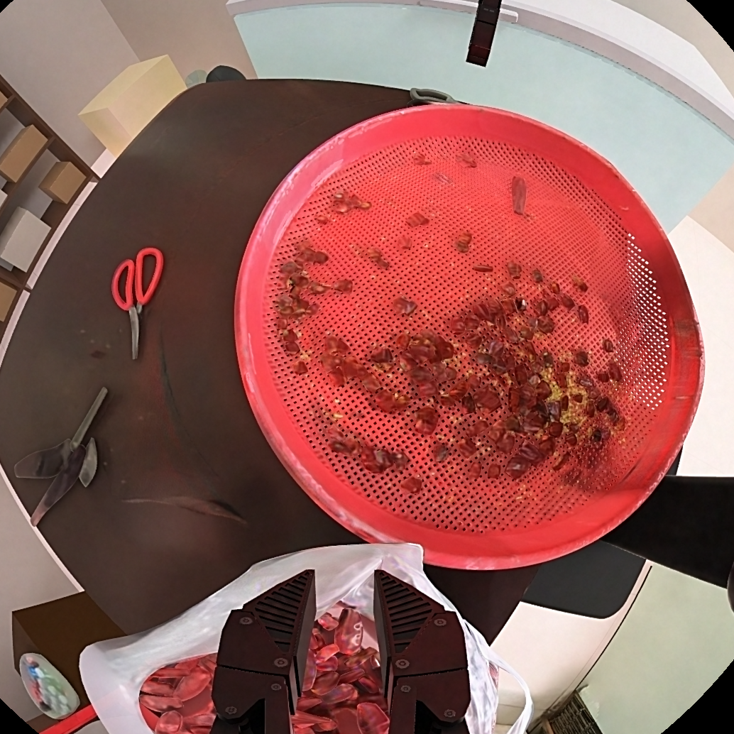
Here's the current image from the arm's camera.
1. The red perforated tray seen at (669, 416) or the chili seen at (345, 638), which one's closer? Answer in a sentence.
Of the red perforated tray seen at (669, 416) and the chili seen at (345, 638), the one nearer the lens is the chili.
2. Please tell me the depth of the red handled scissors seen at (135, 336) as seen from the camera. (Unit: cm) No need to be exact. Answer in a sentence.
The red handled scissors seen at (135, 336) appears at a camera distance of 37 cm.
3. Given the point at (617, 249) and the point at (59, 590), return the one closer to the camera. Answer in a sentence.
From the camera's viewpoint, the closer of the point at (617, 249) and the point at (59, 590) is the point at (617, 249).
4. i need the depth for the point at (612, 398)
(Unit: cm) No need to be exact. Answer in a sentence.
From the lens, the point at (612, 398) is about 30 cm away.
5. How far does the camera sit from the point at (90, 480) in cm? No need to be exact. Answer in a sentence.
Seen from the camera, the point at (90, 480) lies at a depth of 33 cm.
